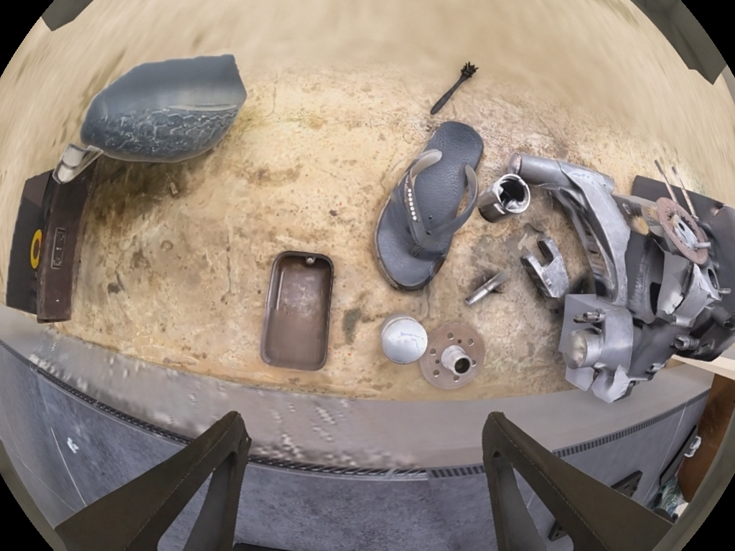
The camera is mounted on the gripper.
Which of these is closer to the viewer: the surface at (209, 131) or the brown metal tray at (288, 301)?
surface at (209, 131)
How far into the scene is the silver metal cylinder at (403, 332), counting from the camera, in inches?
13.6
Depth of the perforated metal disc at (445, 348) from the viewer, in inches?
16.1
